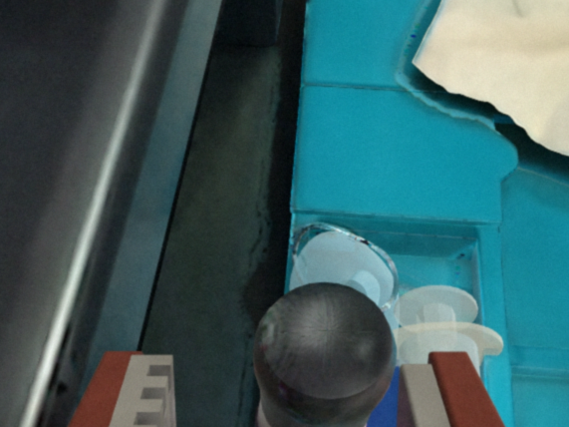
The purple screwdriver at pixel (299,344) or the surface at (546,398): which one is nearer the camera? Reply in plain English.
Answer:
The purple screwdriver at pixel (299,344), by the look of it.
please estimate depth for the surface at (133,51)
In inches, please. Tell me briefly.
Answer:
It's roughly 4.9 in from the lens.
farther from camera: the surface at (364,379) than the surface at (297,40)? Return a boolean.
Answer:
False
